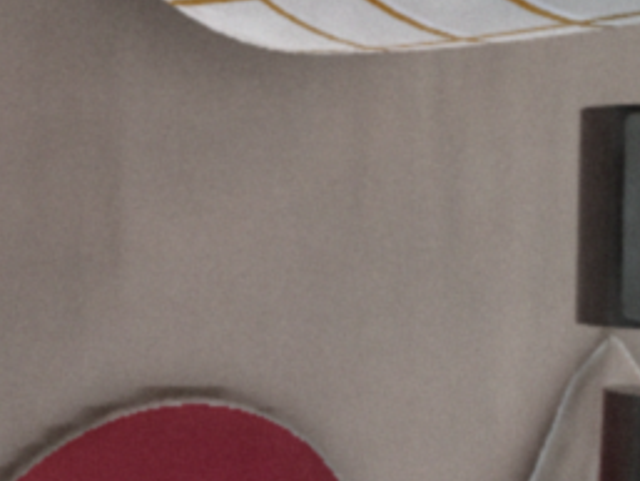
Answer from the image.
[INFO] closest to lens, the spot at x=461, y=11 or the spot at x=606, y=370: spot at x=461, y=11
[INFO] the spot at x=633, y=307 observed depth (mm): 163
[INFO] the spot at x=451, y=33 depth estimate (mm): 153
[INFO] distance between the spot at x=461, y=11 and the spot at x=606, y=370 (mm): 144
